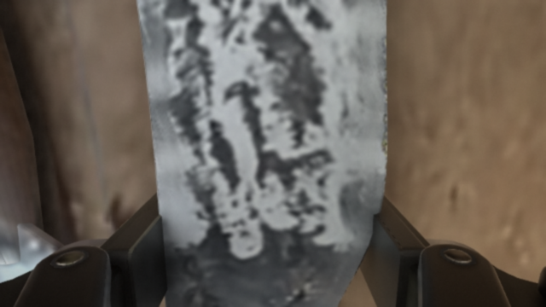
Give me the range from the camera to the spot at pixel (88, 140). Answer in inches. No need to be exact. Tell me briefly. The camera sees the spot at pixel (88, 140) at a depth of 4 inches.
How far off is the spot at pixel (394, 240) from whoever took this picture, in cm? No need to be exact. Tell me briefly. Measured from the camera, the spot at pixel (394, 240) is 7 centimeters away.
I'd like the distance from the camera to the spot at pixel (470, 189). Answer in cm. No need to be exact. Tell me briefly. The distance between the lens and the spot at pixel (470, 189) is 12 centimeters.
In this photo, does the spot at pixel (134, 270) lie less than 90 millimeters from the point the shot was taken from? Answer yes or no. Yes.
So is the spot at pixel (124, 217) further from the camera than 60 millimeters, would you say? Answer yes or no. Yes.
